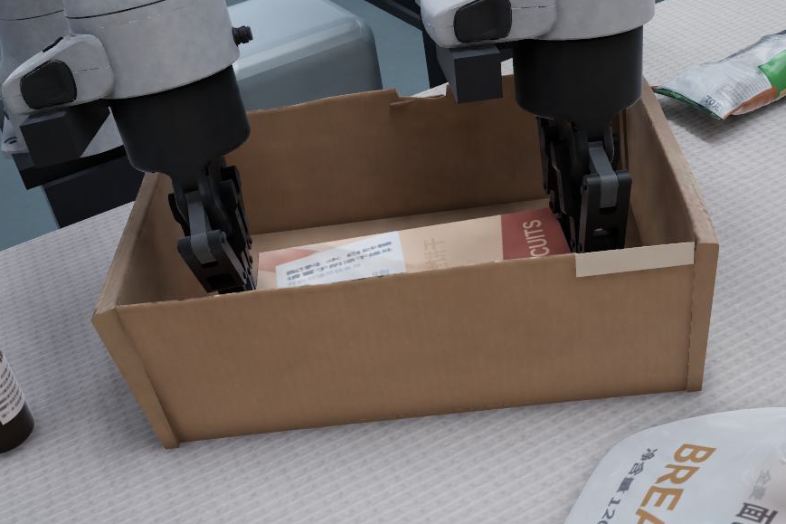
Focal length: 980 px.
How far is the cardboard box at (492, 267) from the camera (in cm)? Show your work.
Actual span ≈ 35.8 cm
Opposite edges: (104, 343), (712, 225)
Span in the image = √((712 − 104)² + (343 − 225)²) = 619 px
Distance = focal length × actual span ÷ span in the image = 980 × 35.8 ÷ 619 = 56.7 cm
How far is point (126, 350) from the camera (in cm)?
58.2
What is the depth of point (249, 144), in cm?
77.6
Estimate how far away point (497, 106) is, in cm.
75.8
